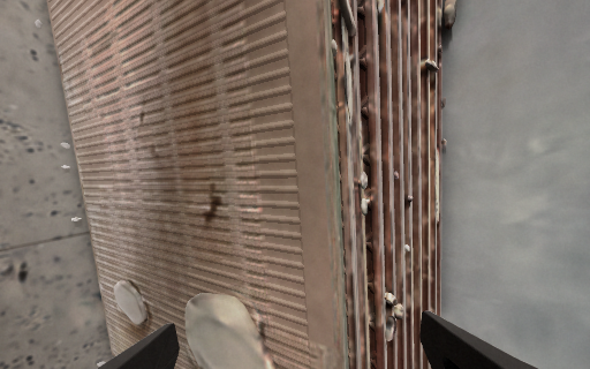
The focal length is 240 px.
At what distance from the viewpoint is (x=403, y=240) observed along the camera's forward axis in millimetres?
128

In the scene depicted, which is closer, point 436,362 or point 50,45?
point 436,362

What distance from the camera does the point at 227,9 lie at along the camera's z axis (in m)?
0.110

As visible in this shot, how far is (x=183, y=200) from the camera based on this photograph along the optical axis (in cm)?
14.6

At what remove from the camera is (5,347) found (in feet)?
0.648

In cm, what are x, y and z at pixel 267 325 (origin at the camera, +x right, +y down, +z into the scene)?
(-1.4, 7.5, 12.6)

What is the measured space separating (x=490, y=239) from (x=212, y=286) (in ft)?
0.547

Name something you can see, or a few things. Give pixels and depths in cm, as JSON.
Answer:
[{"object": "tile", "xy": [386, 130], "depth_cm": 11.3}]

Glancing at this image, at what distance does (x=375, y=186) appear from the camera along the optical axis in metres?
0.111

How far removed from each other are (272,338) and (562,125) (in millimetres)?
176

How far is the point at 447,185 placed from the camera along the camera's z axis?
0.151 m

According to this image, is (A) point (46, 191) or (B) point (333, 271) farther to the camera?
(A) point (46, 191)

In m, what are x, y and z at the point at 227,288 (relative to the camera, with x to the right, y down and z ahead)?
(-0.039, 0.061, 0.138)

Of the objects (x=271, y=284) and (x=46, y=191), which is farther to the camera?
(x=46, y=191)

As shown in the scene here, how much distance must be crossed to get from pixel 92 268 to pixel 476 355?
0.300 meters

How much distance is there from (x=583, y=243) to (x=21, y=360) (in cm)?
40.1

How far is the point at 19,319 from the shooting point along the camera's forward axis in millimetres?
202

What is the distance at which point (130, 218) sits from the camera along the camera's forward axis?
0.183 meters
